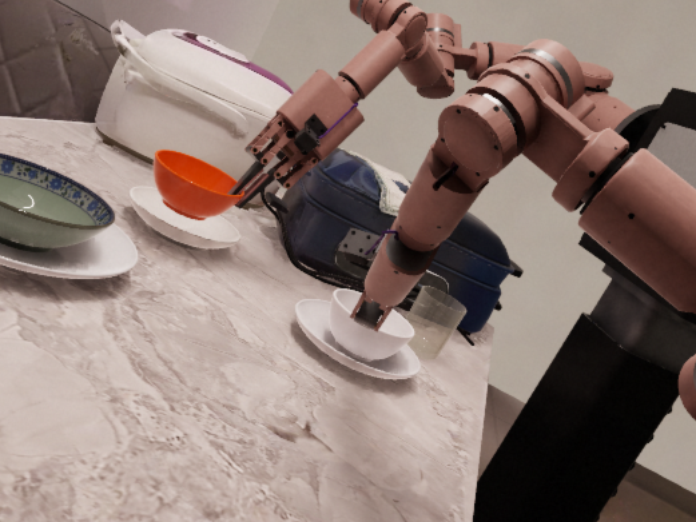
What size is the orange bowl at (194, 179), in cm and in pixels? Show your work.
Physical span ~ 9.9 cm
Opposite edges: (153, 169), (230, 207)
Span in the image = sqrt((230 - 153)**2 + (207 - 169)**2) = 86 px
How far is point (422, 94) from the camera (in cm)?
124.0
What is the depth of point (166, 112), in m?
1.159
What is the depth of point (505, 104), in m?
0.470
